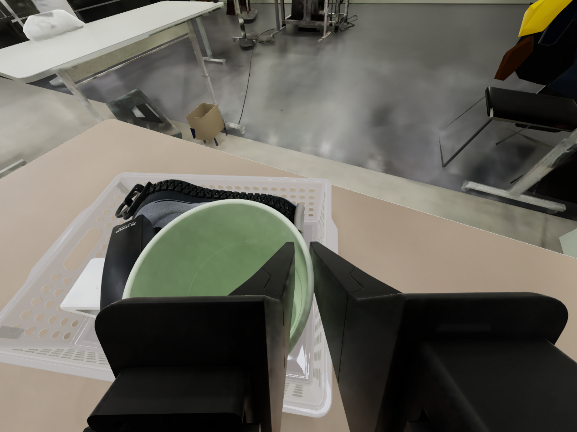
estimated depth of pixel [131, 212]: 9.2 inches
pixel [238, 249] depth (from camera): 6.4 inches
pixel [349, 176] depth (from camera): 62.9 inches
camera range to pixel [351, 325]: 2.2 inches
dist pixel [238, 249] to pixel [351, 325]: 4.8 inches
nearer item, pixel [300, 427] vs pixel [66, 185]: pixel [300, 427]
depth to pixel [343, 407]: 7.4 inches
